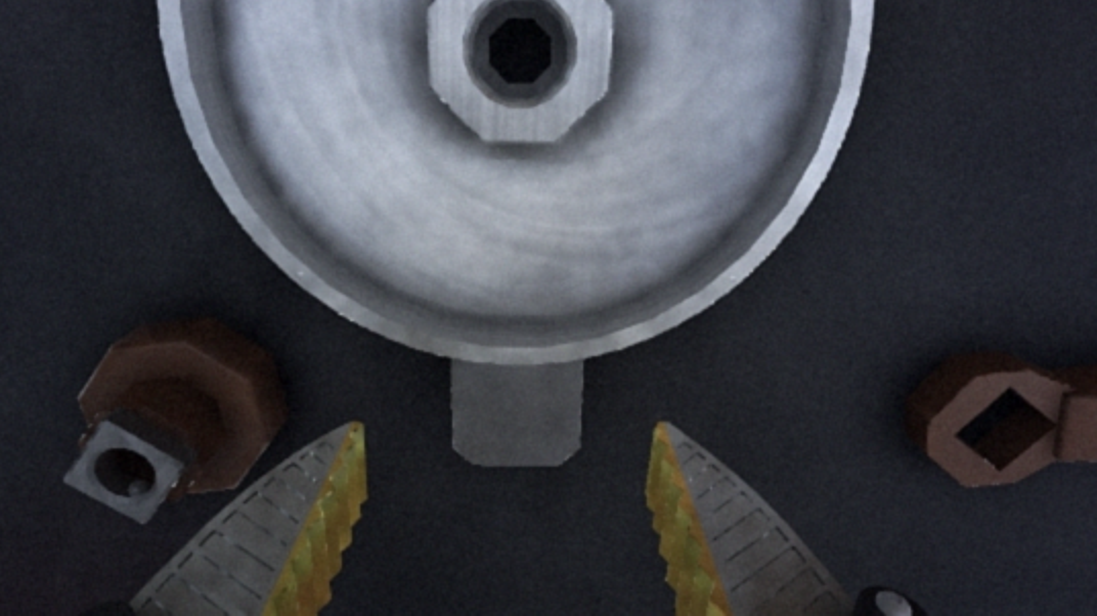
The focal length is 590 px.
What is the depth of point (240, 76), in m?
0.107
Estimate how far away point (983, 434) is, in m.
0.156
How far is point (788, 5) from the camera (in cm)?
10.6
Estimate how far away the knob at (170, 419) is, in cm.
12.9
